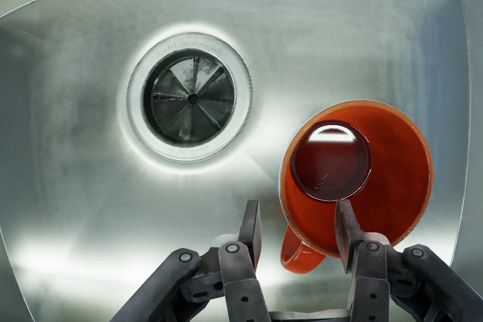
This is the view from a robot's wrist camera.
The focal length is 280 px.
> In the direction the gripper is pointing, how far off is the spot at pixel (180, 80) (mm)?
142 mm
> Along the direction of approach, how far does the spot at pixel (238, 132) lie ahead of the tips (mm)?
105 mm
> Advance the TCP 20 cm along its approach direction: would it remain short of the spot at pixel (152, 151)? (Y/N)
N
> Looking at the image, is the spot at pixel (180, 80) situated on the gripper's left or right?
left
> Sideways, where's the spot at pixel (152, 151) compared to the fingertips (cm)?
left: 12.8 cm
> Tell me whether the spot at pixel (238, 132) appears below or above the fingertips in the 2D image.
above
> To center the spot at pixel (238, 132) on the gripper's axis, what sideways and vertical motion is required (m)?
left: 0.048 m / up: 0.014 m
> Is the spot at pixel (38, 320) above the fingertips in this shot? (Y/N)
N
